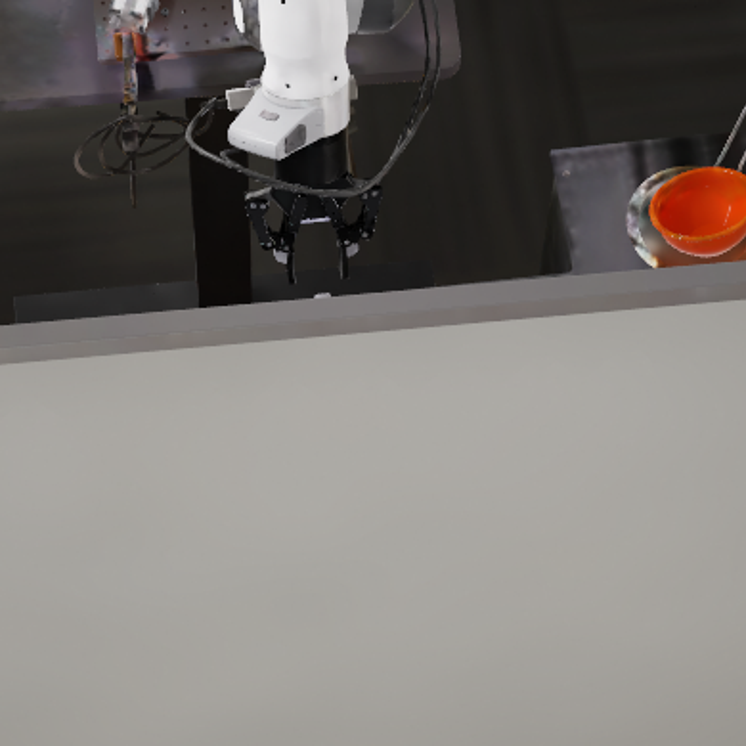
- range to the orange bowl: 2.67 m.
- width of the orange bowl in scene: 0.10 m.
